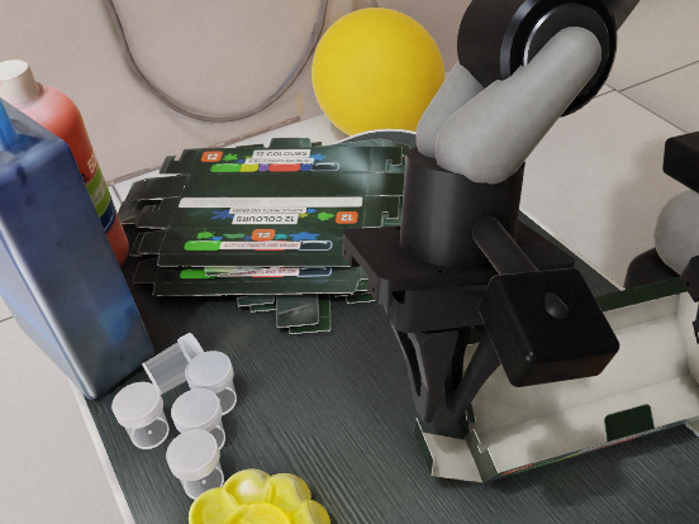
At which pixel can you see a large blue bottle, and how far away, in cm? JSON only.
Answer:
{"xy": [85, 336], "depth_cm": 47.6}

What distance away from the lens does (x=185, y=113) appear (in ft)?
3.608

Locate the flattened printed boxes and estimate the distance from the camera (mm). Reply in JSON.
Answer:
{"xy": [245, 194], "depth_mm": 641}

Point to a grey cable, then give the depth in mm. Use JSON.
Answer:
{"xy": [171, 106], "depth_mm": 1085}

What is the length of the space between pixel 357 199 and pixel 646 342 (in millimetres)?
257

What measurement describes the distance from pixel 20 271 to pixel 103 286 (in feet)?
0.187

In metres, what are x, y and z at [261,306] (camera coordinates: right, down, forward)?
(-0.066, 0.034, 0.562)

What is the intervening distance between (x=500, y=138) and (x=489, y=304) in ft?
0.243

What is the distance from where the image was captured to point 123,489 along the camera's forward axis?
1.507ft

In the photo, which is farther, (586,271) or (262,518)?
(586,271)

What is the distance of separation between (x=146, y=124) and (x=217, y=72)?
12.9 centimetres

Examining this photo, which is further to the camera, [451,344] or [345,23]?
[345,23]

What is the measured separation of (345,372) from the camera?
20.18 inches

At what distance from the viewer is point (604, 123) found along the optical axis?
3.807 ft

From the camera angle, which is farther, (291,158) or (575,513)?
(291,158)

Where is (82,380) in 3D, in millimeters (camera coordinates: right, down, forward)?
(-174, 78, 492)

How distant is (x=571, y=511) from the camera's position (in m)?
0.424

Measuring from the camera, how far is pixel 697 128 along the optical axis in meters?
1.135

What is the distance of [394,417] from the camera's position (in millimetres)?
482

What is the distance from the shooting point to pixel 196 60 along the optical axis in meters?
1.082
